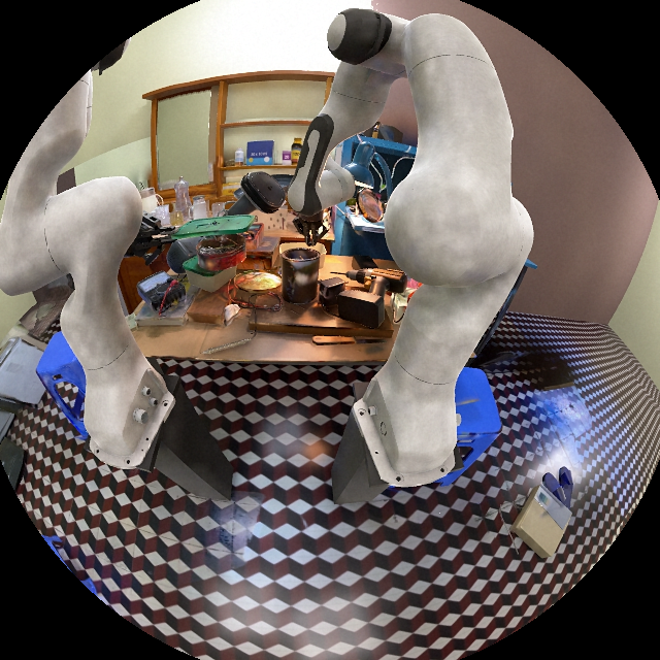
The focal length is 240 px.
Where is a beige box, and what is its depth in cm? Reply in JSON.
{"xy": [535, 510], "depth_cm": 57.7}
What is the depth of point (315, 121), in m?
0.346
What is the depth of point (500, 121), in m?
0.126
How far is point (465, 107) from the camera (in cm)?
13.0
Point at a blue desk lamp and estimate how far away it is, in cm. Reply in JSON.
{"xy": [361, 158], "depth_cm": 58.2}
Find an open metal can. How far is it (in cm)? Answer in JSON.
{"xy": [294, 277], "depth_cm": 57.5}
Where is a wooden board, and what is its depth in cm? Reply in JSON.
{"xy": [306, 323], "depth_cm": 56.6}
